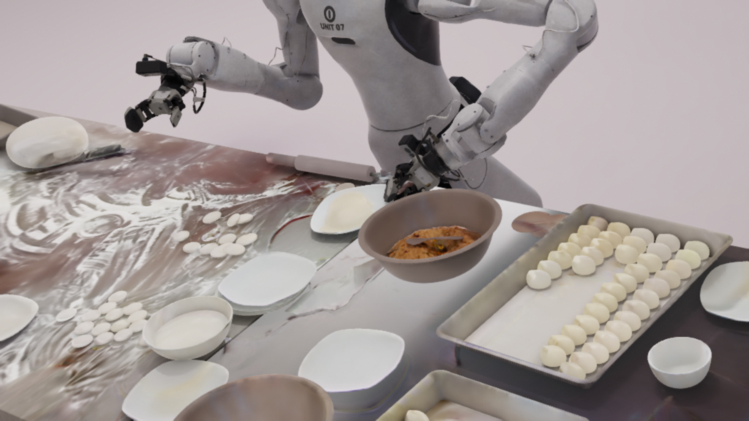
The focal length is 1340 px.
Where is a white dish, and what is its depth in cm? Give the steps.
Position in the image: (197, 335)
Edge pixels: (145, 343), (232, 314)
Size in pixels = sqrt((232 - 145)**2 + (343 - 314)**2) = 92 px
Real size ~ 17.5 cm
Depth = focal length * real size / size in pixels = 1340 * 17.5 / 92 = 254.9 cm
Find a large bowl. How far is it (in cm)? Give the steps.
Position in the image: (482, 221)
Edge pixels: (366, 253), (501, 219)
Size in pixels = sqrt((501 - 366)**2 + (253 - 219)**2) = 139 px
Real size ~ 27.2 cm
Depth = focal length * real size / size in pixels = 1340 * 27.2 / 139 = 262.2 cm
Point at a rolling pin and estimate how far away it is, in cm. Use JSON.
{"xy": [363, 169], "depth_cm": 304.0}
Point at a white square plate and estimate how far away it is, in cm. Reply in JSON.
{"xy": [318, 222], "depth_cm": 291.5}
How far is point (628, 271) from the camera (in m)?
2.482
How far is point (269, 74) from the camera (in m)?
3.360
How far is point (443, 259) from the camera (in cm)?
255.5
